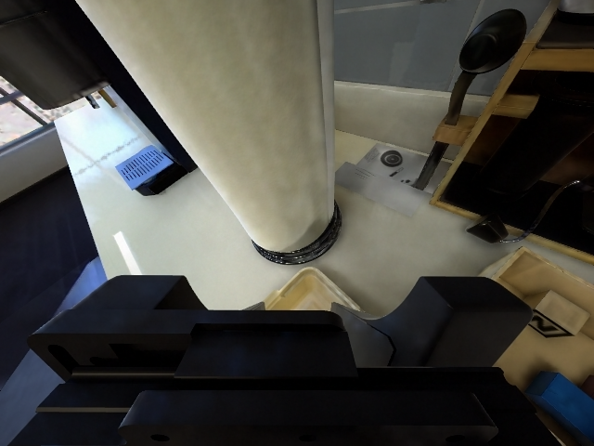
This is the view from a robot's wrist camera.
- estimated depth of the letter cube at (549, 319): 176 mm.
- the blue block at (561, 401) camera range: 154 mm.
- camera range to the black coffee scoop at (484, 50): 166 mm.
- more remote of pixel (291, 240) and pixel (475, 111): Pixel (475, 111).
- distance from camera to pixel (393, 251): 276 mm.
- distance between the black coffee scoop at (484, 50) and the blue block at (561, 401): 308 mm.
- larger camera distance pixel (125, 178) or pixel (510, 155): Pixel (125, 178).
- greater camera distance (pixel (353, 236), pixel (353, 134)): Pixel (353, 134).
